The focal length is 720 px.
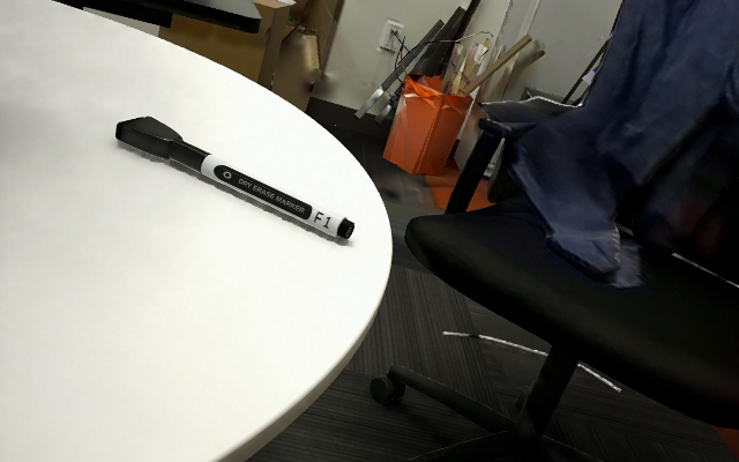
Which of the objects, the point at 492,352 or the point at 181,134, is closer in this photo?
the point at 181,134

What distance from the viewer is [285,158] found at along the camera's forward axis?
38.6 cm

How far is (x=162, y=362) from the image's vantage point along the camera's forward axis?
199 millimetres

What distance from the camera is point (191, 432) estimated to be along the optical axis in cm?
17.7

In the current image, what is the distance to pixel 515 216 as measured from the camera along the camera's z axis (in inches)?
50.56

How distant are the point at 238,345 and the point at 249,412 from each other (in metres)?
0.030

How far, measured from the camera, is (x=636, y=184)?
4.179 feet

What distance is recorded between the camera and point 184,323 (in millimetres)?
218

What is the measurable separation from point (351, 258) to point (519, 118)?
39.27 inches

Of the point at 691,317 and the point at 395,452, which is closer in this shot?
the point at 691,317

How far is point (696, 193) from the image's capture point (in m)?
1.299

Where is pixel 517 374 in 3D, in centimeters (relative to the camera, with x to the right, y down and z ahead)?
(36.4, 35.3, 177.5)

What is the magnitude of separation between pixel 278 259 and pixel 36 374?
0.110m

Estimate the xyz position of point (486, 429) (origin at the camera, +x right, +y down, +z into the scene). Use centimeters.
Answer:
(21.7, 36.7, 134.2)

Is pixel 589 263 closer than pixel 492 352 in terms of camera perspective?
Yes

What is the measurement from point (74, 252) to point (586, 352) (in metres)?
0.830

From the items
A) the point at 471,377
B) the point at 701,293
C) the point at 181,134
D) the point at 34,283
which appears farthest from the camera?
the point at 471,377

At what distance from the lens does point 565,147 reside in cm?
127.3

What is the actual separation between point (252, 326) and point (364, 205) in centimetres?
14.0

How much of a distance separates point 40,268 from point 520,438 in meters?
1.192

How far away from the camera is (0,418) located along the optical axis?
163mm

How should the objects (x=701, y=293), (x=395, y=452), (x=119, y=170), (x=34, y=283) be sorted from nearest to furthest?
1. (x=34, y=283)
2. (x=119, y=170)
3. (x=701, y=293)
4. (x=395, y=452)

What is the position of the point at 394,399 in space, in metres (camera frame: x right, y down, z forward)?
(0.052, 0.349, 1.503)
